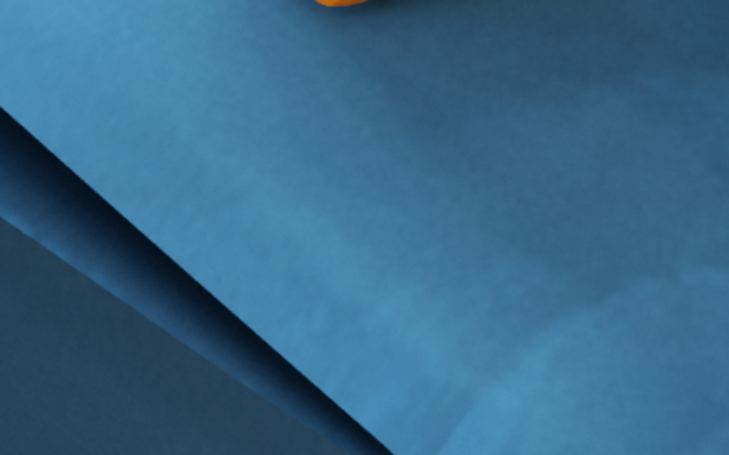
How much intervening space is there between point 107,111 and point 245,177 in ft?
0.05

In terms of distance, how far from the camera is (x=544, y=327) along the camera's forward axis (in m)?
0.34

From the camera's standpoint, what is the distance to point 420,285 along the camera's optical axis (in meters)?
0.34

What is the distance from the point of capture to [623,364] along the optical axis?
13.42 inches

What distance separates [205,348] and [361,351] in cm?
1.5

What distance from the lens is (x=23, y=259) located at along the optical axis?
360 mm

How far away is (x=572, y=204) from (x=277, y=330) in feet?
0.09

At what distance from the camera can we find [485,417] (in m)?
0.34

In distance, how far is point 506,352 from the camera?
0.34 m

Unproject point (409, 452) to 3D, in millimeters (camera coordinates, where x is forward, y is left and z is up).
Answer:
(343, -4, -19)

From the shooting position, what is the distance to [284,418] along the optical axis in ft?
1.15

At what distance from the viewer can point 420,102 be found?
0.35 metres

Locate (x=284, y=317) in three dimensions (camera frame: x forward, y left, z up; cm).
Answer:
(34.7, 0.7, -0.8)

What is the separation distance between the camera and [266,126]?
1.153ft

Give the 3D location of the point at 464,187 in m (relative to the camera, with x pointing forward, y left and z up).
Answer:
(0.347, -0.008, 0.003)
